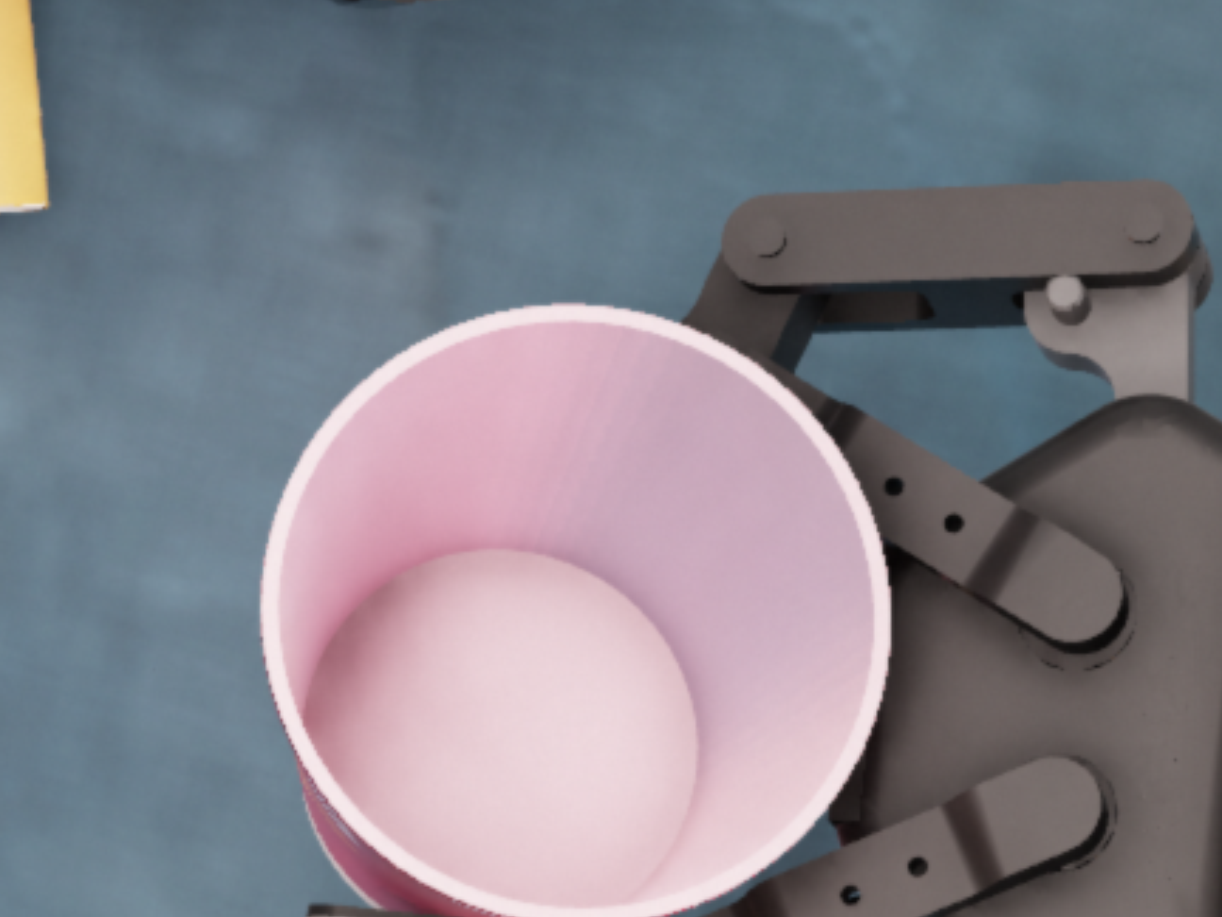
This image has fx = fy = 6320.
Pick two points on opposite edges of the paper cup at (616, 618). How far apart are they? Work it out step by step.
Real size ≈ 7.6 cm
Opposite edges: (260, 618), (890, 618)
Size in the image = 890 − 260 = 630 px
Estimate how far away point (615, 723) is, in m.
0.849
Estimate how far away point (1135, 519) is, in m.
0.785
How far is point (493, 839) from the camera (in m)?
0.846
